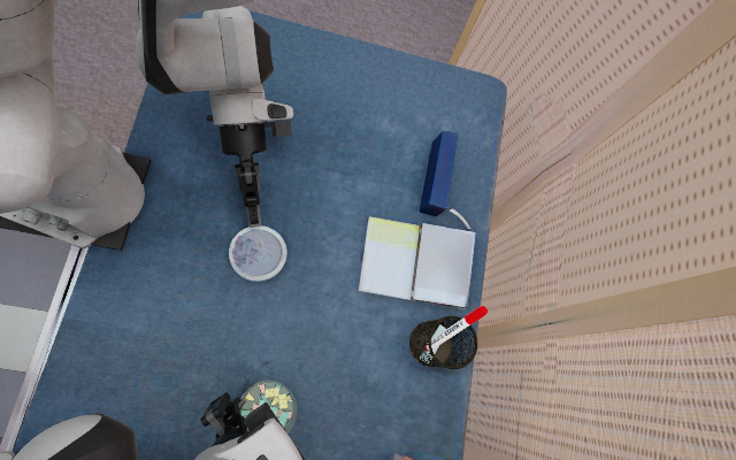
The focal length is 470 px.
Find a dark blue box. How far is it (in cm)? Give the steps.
Position in the image: (439, 192)
Edges: (432, 216), (446, 131)
Size in pixels = sqrt((446 - 432)^2 + (216 - 131)^2) = 86 px
Actual size ≈ 17.1 cm
Depth = focal length * actual size / size in pixels = 470 * 17.1 / 86 = 93.5 cm
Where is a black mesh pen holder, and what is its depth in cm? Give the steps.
Position in the image: (418, 336)
Edges: (409, 342), (477, 342)
Size in pixels = 477 - 409 = 68 px
Actual size ≈ 12.5 cm
Depth = focal length * actual size / size in pixels = 470 * 12.5 / 68 = 86.4 cm
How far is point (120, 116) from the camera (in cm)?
160.8
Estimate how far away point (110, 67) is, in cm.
164.7
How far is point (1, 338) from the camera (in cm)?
76.1
